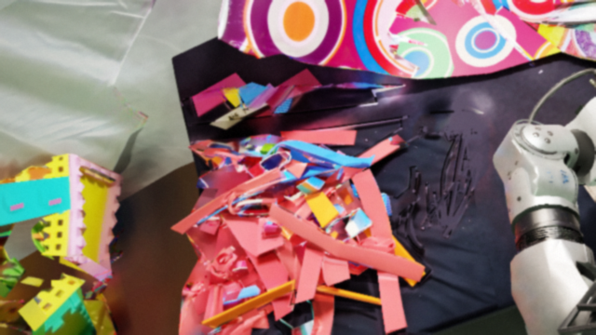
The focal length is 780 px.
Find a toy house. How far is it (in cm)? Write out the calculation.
Pixel: (75, 246)
Opposite edges: (10, 183), (112, 228)
Span in the image = √((112 - 10)² + (228 - 183)²) = 111 px
True span ≈ 19.8 cm
Distance = focal length · true span / span in the image = 780 · 19.8 / 111 = 139.1 cm
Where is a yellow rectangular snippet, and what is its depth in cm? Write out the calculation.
Pixel: (319, 200)
Opposite edges: (314, 193), (331, 221)
Span in the image = √((331 - 314)² + (221 - 193)²) = 33 px
True span ≈ 4.3 cm
Distance = focal length · true span / span in the image = 780 · 4.3 / 33 = 101.6 cm
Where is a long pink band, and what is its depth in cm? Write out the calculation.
Pixel: (389, 262)
Opposite edges: (269, 214), (420, 277)
Span in the image = √((420 - 269)² + (277 - 214)²) = 164 px
True span ≈ 21.3 cm
Distance = focal length · true span / span in the image = 780 · 21.3 / 164 = 101.3 cm
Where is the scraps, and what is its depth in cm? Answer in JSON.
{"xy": [236, 85], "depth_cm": 116.2}
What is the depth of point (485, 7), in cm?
101.9
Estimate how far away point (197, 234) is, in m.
1.088
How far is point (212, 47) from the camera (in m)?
1.216
